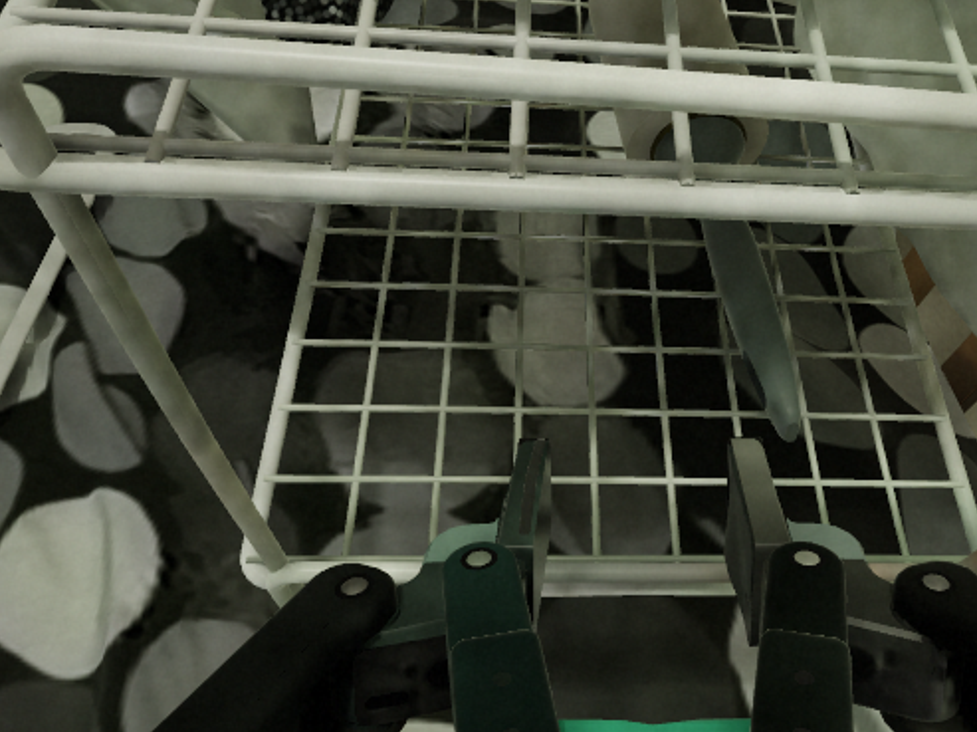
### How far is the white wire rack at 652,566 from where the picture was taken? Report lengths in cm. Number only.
26.7

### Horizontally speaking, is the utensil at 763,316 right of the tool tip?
Yes.

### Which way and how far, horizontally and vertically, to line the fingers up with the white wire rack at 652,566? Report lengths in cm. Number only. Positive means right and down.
0.6, 7.0

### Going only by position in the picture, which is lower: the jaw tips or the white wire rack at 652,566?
The white wire rack at 652,566.

